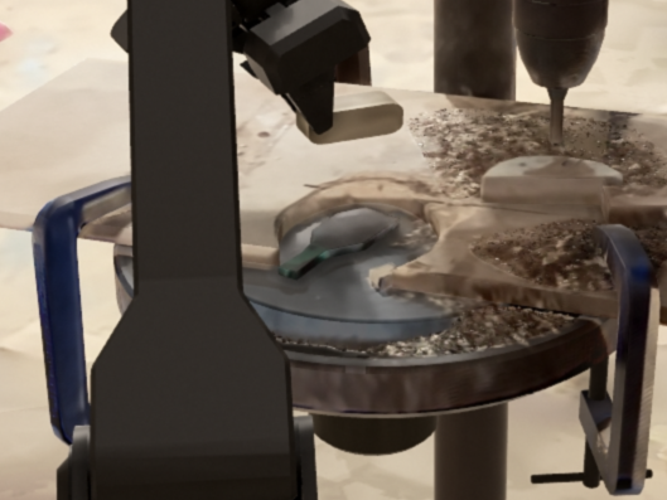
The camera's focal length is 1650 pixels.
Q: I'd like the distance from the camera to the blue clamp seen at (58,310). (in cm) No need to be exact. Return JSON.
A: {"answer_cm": 100}
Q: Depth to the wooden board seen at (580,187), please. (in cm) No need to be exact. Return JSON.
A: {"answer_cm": 101}
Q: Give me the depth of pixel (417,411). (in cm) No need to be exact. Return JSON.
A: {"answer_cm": 89}
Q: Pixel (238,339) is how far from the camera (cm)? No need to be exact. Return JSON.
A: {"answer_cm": 57}
